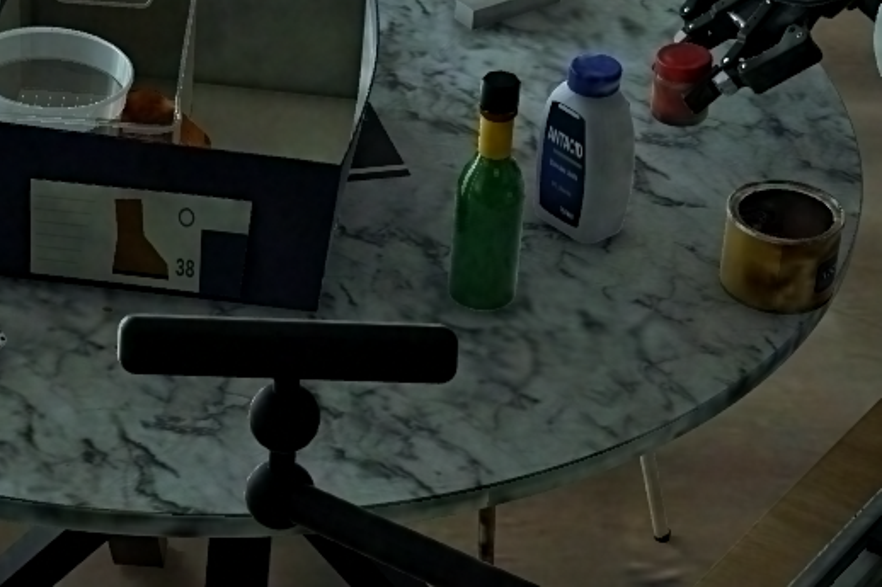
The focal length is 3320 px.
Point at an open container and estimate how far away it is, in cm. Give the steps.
Location: (801, 262)
Opposite edges: (723, 240), (839, 254)
Size in pixels = √((839 − 723)² + (254 − 240)²) = 117 px
Physical size ≈ 8.2 cm
Distance from the camera = focal length × physical size / size in pixels = 3320 × 8.2 / 117 = 232.7 cm
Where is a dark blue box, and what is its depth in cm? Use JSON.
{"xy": [295, 152], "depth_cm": 252.6}
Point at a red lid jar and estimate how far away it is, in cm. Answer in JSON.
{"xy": [670, 113], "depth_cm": 253.4}
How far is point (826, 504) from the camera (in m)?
2.23
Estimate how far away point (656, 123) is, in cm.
259.9
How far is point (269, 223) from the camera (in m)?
2.31
